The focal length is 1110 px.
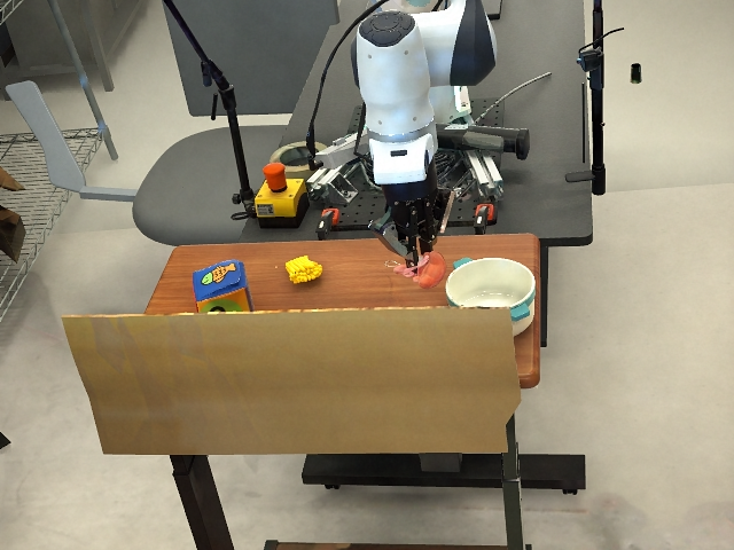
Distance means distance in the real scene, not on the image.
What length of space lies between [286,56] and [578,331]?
0.99 m

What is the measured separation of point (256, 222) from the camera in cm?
195.6

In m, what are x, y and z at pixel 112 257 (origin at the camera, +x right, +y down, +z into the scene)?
(-0.747, -0.052, 3.249)

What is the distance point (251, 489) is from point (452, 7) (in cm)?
133.5

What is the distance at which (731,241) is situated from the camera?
292.8 centimetres

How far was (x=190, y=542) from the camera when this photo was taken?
7.578 feet

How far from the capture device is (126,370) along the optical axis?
58.74 inches

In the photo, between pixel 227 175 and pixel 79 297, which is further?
pixel 79 297

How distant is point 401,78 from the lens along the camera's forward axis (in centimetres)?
133.1

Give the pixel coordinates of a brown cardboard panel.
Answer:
(198, 356)

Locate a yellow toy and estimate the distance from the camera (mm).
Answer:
(304,265), 1703 mm

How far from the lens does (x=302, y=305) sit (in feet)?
5.45

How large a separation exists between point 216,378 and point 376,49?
1.607 ft

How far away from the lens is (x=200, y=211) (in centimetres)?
247.1

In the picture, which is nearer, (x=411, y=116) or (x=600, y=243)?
(x=411, y=116)

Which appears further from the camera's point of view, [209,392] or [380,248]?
[380,248]

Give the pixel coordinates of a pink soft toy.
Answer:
[429,275]

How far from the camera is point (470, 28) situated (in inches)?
54.73

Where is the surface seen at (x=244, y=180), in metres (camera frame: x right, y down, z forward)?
(-0.221, -0.171, 2.001)

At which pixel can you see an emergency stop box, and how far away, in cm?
(276, 195), 191.0 cm

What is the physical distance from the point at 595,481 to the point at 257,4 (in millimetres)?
1365
